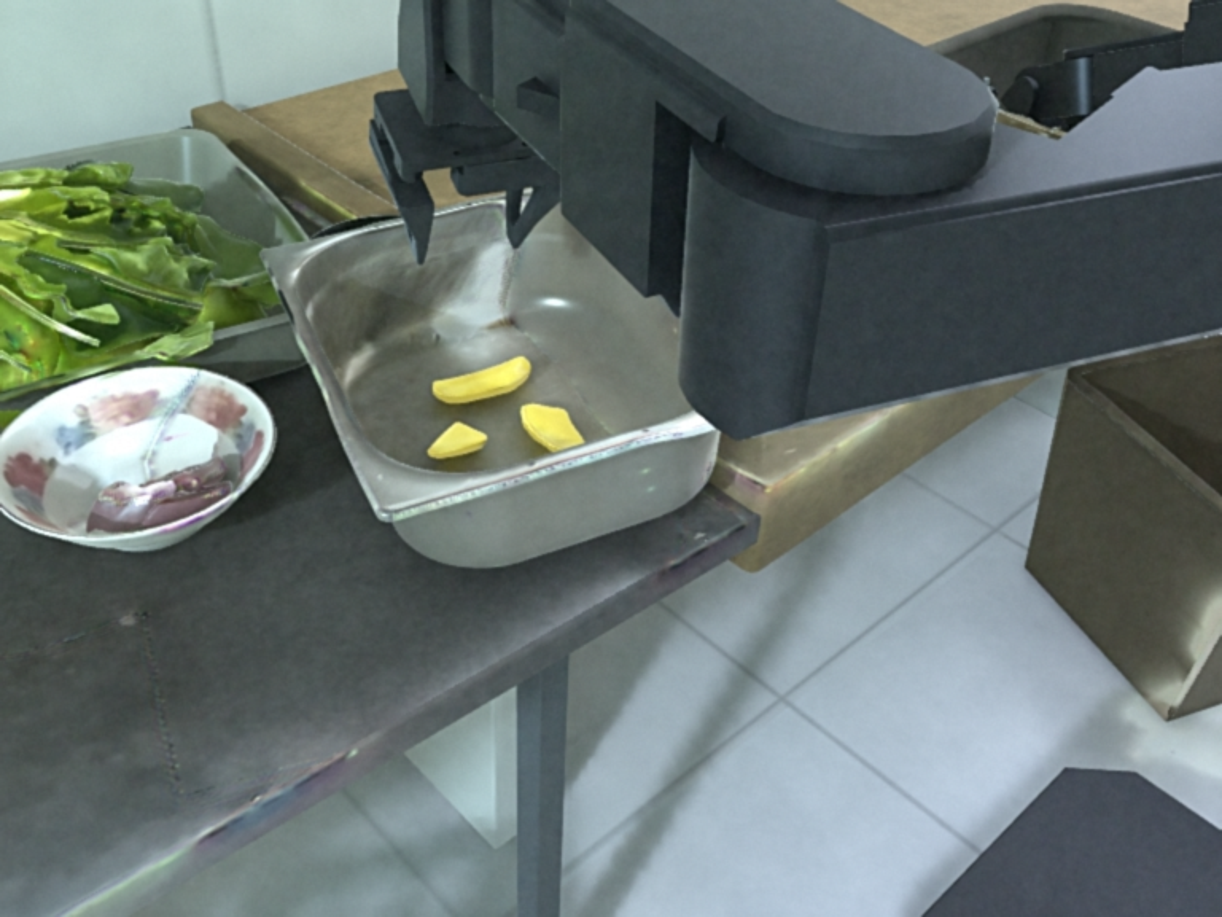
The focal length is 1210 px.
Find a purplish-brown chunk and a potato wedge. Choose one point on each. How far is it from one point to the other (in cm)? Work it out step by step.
Purplish-brown chunk: at (132, 508), depth ~ 75.1 cm
Potato wedge: at (540, 422), depth ~ 84.0 cm
Difference across the image ~ 25.5 cm
Depth difference = 84.0 - 75.1 = 8.9 cm
Total distance = sqrt(difference across the image**2 + depth difference**2) = sqrt(25.5**2 + 8.9**2) = 27.0 cm
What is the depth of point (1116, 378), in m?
1.945
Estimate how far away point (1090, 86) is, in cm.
126.4
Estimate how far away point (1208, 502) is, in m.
1.661
